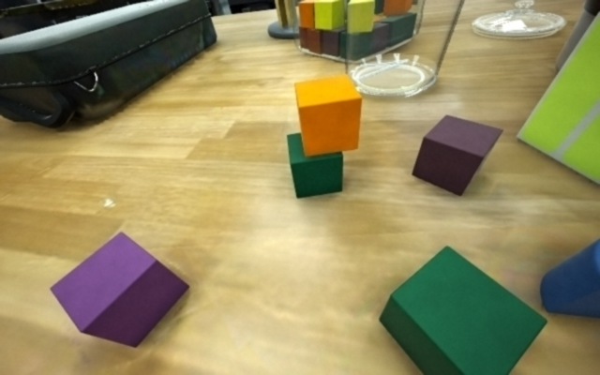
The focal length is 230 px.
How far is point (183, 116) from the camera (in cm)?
21.5
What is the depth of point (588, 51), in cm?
9.9
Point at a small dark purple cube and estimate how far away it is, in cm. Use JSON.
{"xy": [442, 158], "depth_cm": 10.8}
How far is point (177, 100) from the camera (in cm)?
24.4
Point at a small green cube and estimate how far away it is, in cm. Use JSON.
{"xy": [427, 314], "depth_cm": 5.8}
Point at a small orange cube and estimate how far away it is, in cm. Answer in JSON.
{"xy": [341, 112], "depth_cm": 9.3}
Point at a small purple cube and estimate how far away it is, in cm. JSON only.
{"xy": [132, 307], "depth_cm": 7.6}
